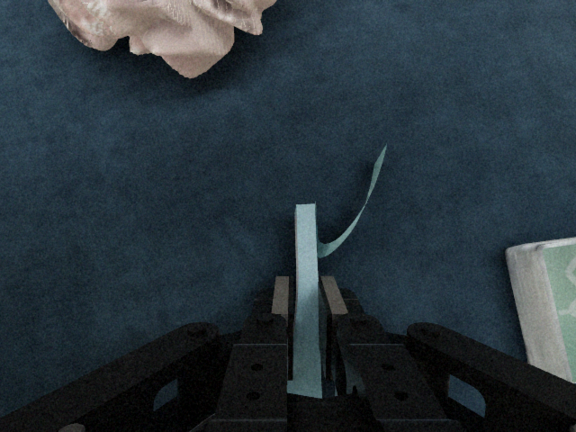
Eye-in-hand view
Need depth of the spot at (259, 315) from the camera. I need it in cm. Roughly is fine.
11 cm.
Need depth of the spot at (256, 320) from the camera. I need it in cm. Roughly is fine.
11 cm.
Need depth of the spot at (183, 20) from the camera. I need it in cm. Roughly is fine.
13 cm.
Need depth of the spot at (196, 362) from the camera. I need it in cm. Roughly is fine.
9 cm.
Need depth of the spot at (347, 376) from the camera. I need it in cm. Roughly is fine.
9 cm.
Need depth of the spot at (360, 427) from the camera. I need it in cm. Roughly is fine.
7 cm.
